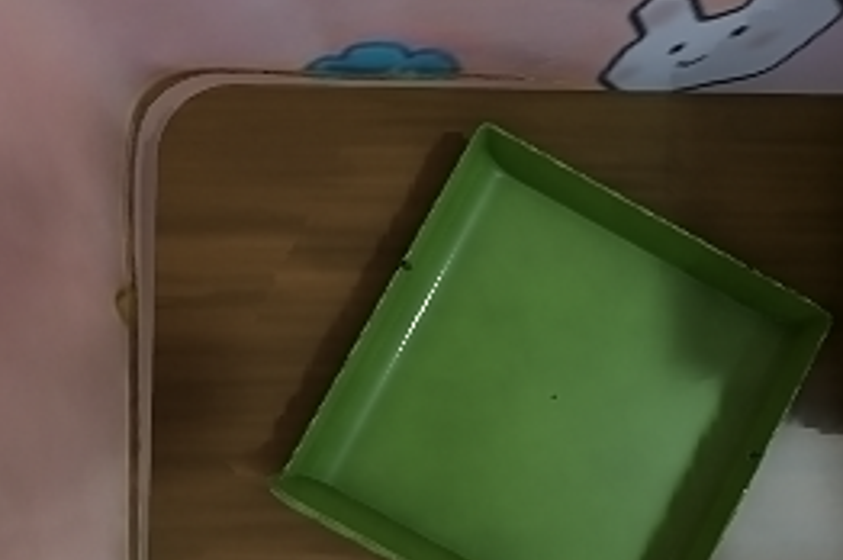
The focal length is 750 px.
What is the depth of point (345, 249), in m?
0.392
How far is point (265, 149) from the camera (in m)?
0.392
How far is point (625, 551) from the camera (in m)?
0.390
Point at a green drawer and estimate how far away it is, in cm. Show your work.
Location: (612, 333)
Endpoints: (370, 321), (731, 521)
Size in the image = sqrt((731 - 370)**2 + (521 - 321)**2) = 413 px
Physical size ~ 20.3 cm
Distance = focal length * physical size / size in the image = 750 * 20.3 / 413 = 36.9 cm
